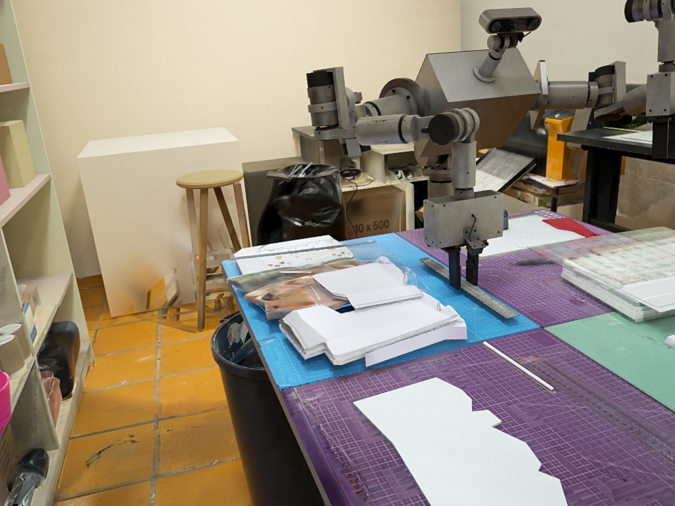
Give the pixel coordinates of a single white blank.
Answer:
(432,429)

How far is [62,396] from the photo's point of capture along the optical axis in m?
2.072

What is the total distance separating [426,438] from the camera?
2.287 ft

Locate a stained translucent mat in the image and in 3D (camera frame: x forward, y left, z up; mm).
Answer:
(645,253), at (1119, -599, -2)

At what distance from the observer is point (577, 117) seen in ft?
7.181

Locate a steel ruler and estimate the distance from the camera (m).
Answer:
[485,298], 1.038 m

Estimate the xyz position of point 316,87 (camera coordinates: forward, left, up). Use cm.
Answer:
(110.1, 4.0, 31.7)

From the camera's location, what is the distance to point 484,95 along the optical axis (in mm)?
1526

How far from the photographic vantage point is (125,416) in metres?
2.192

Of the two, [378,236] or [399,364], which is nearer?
[399,364]

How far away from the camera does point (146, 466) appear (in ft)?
6.265

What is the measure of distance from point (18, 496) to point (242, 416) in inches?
26.67

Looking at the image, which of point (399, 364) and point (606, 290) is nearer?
point (399, 364)

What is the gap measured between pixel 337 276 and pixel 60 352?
1507 millimetres

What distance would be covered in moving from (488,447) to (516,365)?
0.653ft

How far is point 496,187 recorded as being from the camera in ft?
8.428

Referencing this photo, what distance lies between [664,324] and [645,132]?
1305 millimetres

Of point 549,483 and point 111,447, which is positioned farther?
point 111,447

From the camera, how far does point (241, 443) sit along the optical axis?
5.017ft

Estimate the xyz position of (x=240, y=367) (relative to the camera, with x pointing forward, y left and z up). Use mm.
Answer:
(1376, 233, -276)
